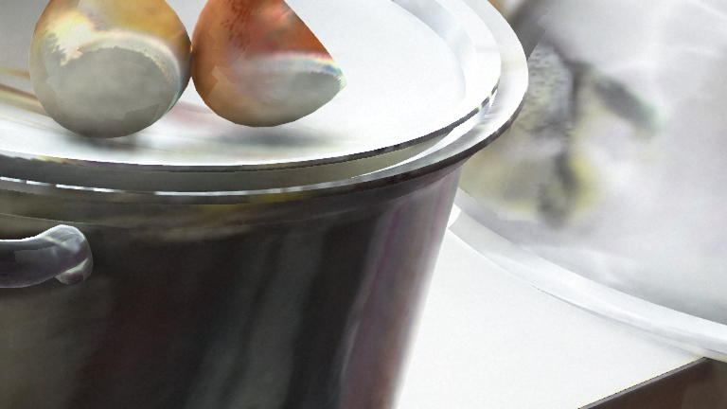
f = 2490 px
**depth of the spot at (486, 36) relative to the spot at (236, 242), how much more
I need it in centimeters.**
9.7 centimetres.

**How far is the spot at (236, 242) to the spot at (486, 36)? I need it in centimeters.**
12.7 centimetres.

**Checking: how far is the spot at (151, 391) from my camera right now? I need it in centimeters.**
58.3 centimetres.

**What distance separates the spot at (434, 174) from the spot at (190, 304)? I need it in centimeters.**
7.0 centimetres.

**What's the z-distance of the spot at (102, 143) from the camera? I need it in centimeters.**
60.7 centimetres.

**The spot at (151, 391) to the spot at (206, 147), how far? I need it in centimeters.**
6.5 centimetres.

**camera to the spot at (434, 174) distance pls
I need it in centimeters.**
60.2 centimetres.

